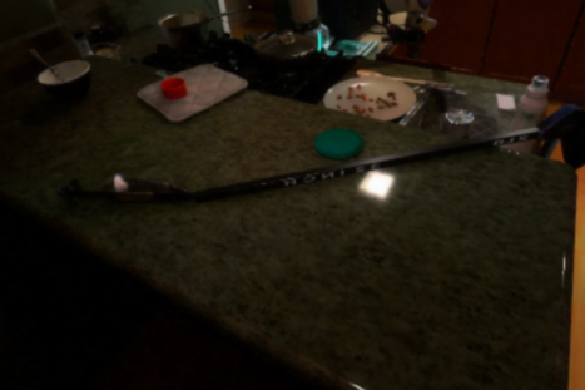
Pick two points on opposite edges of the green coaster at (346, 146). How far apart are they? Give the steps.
Physical size ≈ 9.0 cm
Opposite edges: (314, 144), (364, 144)
Size in pixels = 364 − 314 = 50 px
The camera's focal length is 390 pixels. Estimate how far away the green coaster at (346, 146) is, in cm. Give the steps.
Depth = focal length × physical size / size in pixels = 390 × 9.0 / 50 = 70.2 cm
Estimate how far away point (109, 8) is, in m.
1.67
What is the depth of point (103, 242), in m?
0.58
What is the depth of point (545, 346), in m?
0.41
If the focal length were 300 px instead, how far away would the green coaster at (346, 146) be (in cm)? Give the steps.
Depth = focal length × physical size / size in pixels = 300 × 9.0 / 50 = 54.0 cm
